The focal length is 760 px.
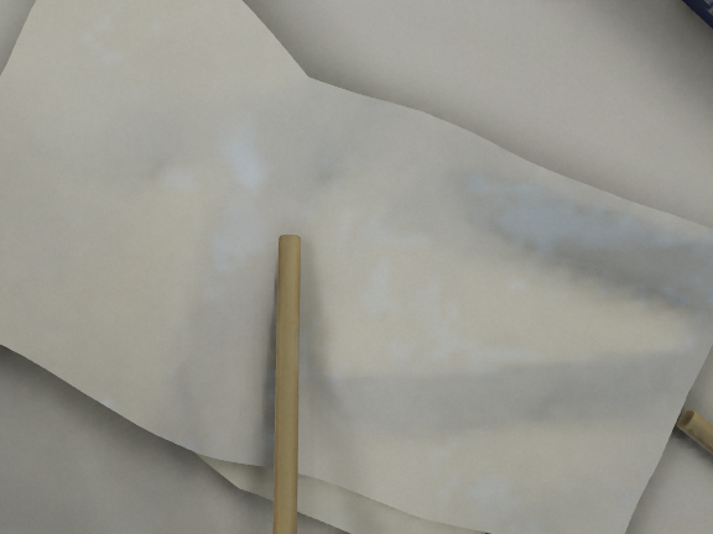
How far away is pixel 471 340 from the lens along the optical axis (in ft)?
0.58

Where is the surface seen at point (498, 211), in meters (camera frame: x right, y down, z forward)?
(0.032, -0.012, 0.172)

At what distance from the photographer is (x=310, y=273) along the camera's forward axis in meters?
0.18

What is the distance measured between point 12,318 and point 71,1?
7.1cm

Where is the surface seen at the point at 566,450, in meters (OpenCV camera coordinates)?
(0.049, 0.043, 0.182)

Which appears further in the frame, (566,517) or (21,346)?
(566,517)

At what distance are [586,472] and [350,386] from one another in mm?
59

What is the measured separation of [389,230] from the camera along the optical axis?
0.18 meters

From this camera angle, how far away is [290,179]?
0.17 metres

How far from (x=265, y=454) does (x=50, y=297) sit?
0.06 m

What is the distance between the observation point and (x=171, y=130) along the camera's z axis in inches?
6.50

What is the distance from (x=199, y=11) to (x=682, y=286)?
0.404 ft

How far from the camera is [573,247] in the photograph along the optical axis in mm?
173

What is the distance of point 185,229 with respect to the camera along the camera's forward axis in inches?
6.51

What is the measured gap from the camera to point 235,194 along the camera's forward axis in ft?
0.56
